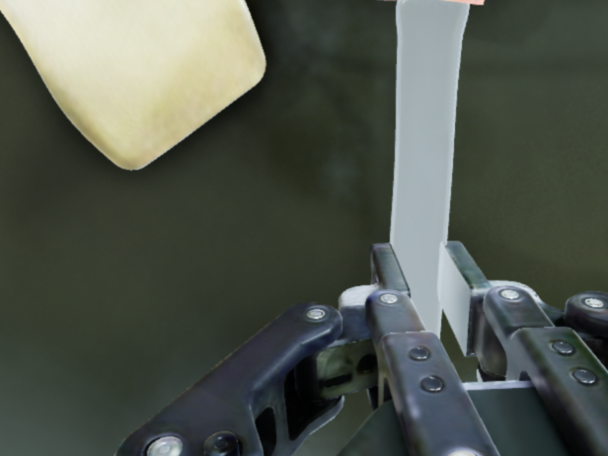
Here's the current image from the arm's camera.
Is the spot at pixel <598, 97> or the spot at pixel <171, 305> the nearer one? Answer in a sentence.
The spot at pixel <598, 97> is nearer the lens.
Find the depth of the spot at pixel <303, 430>. Report lengths in inches. Tell me briefly.
Estimated at 4.4 inches.
I want to know how far the spot at pixel <591, 408> is from the camera. Report lengths in inches. Tell me briefly.
2.9 inches, roughly.
Depth of the spot at pixel <514, 174> from the viewer in inches? Tell me briefly.
Around 6.8 inches.
From where this photo was taken, how far away is the spot at pixel <129, 266> in inches? Tell me briefly.
Roughly 7.6 inches from the viewpoint.
Depth of the spot at pixel <555, 151> from the viewer in inches? Answer in a sentence.
It's roughly 6.7 inches from the lens.
